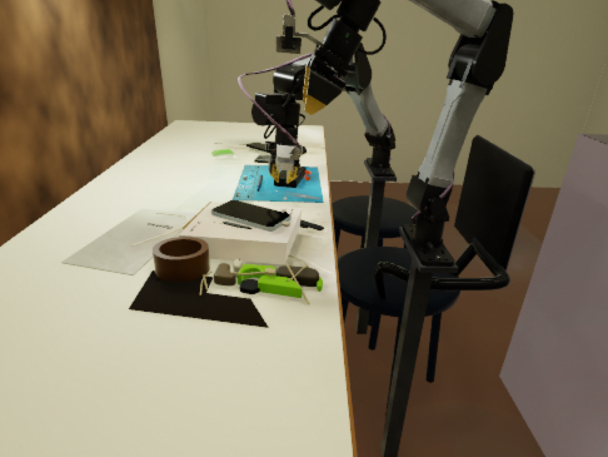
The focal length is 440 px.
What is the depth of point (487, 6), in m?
0.743
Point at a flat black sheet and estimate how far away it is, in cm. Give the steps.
Pixel: (169, 301)
Opposite edges: (140, 290), (253, 305)
Size in pixels = √((253 - 140)² + (305 - 290)²) = 114 px
Actual size ≈ 20.4 cm
Distance from the camera = focal length × actual size / size in pixels = 440 × 20.4 / 114 = 78.7 cm
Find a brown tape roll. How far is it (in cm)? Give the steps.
Pixel: (170, 268)
Opposite edges: (154, 259), (208, 259)
Size in pixels = 208 - 154 = 54 px
Actual size ≈ 9.5 cm
Distance from the camera = focal length × actual size / size in pixels = 440 × 9.5 / 54 = 77.4 cm
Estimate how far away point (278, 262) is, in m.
0.863
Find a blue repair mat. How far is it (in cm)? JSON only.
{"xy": [304, 188], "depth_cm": 129.1}
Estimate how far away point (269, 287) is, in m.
0.770
